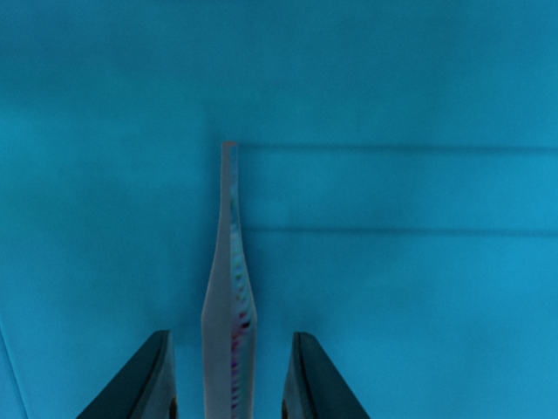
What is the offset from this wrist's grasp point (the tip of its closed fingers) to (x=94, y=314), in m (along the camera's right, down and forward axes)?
(-0.028, -0.008, 0.003)

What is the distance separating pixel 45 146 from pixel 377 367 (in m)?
0.083

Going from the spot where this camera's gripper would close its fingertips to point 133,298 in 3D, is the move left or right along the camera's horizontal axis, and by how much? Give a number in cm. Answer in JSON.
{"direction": "left", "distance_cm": 2.0}

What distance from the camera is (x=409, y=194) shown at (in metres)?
0.089

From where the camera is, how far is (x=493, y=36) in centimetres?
7.5

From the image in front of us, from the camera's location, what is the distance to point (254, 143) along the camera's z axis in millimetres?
82

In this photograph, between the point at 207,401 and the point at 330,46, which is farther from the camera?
the point at 207,401

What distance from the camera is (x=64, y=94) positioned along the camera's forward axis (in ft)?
0.251

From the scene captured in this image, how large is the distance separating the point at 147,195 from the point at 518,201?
0.067 m

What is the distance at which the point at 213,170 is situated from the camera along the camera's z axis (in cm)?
8.4

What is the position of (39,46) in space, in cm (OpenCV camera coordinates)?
(-3.6, -2.5, 7.3)

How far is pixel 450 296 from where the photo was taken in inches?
4.00

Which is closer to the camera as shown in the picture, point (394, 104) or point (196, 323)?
point (394, 104)

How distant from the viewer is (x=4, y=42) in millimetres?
72

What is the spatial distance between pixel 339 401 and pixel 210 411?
0.041 metres

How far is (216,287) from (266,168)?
0.023m

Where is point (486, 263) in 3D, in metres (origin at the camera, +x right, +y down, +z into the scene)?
(0.041, 0.011, 0.098)

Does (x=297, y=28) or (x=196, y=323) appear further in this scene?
(x=196, y=323)

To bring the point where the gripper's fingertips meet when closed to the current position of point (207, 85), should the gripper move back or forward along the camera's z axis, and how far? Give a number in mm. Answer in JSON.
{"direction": "back", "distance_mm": 20}

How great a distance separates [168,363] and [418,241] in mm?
51

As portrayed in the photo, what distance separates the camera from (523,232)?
0.309ft

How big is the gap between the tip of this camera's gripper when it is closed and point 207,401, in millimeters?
13

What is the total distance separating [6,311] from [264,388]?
5.8cm

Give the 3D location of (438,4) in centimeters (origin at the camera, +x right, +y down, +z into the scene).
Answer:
(2.3, -3.0, 7.3)

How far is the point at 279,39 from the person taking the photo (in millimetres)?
74
